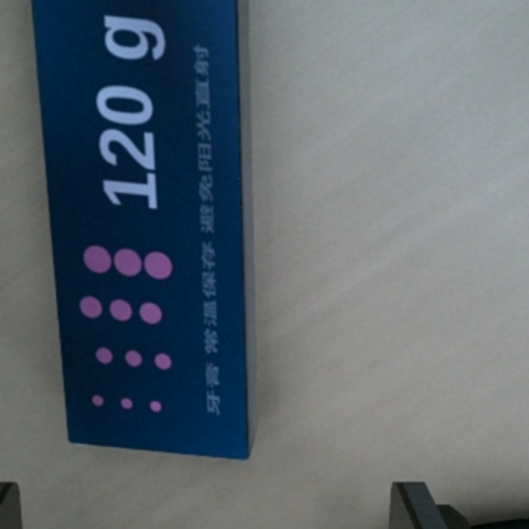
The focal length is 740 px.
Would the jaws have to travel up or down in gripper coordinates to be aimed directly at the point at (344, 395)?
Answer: Down
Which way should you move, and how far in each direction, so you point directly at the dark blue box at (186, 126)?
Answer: Left by 0.007 meters and up by 0.086 meters
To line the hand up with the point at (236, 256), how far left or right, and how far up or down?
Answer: Right by 0.007 meters and up by 0.048 meters
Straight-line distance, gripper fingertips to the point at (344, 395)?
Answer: ~0.100 meters
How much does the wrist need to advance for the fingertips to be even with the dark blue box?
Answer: ~0.055 meters
